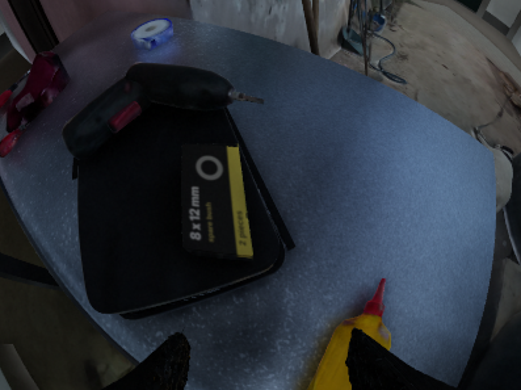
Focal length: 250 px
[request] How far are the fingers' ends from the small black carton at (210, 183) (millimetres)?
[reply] 118
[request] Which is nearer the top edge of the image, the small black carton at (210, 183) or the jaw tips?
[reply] The small black carton at (210, 183)
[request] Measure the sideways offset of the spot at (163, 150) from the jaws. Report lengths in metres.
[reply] left by 0.094
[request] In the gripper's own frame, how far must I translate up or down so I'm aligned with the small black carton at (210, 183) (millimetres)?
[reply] up by 37
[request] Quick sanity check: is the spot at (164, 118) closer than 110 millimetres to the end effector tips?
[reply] Nope
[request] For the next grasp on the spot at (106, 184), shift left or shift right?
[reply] left
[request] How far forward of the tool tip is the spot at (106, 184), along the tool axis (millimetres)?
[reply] 130
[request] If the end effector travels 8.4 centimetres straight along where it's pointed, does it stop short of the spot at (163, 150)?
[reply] Yep
